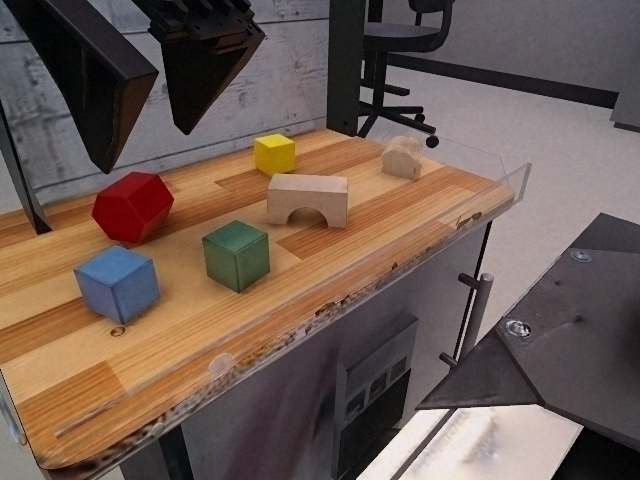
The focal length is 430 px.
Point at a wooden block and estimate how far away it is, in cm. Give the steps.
Pixel: (331, 207)
Opposite edges: (267, 198), (347, 202)
Size in the image = √((347 - 267)² + (202 - 198)²) = 80 px
Actual size ≈ 6.0 cm
Distance from the camera = focal length · actual size / size in the image = 430 · 6.0 / 80 = 32.2 cm
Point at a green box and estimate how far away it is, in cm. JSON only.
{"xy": [228, 258], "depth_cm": 25.1}
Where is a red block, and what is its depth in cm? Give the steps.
Pixel: (124, 213)
Opposite edges: (103, 230), (162, 182)
Size in the image = √((162 - 103)² + (230 - 182)²) = 76 px
Actual size ≈ 5.3 cm
Distance from the camera = focal length · actual size / size in the image = 430 · 5.3 / 76 = 30.0 cm
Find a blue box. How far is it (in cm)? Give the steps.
Pixel: (121, 296)
Opposite edges: (85, 304), (153, 265)
Size in the image = √((153 - 85)² + (304 - 265)²) = 78 px
Actual size ≈ 4.5 cm
Distance from the camera = focal length · actual size / size in the image = 430 · 4.5 / 78 = 24.8 cm
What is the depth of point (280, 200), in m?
0.323
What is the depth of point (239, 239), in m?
0.258
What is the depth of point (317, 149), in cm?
47.4
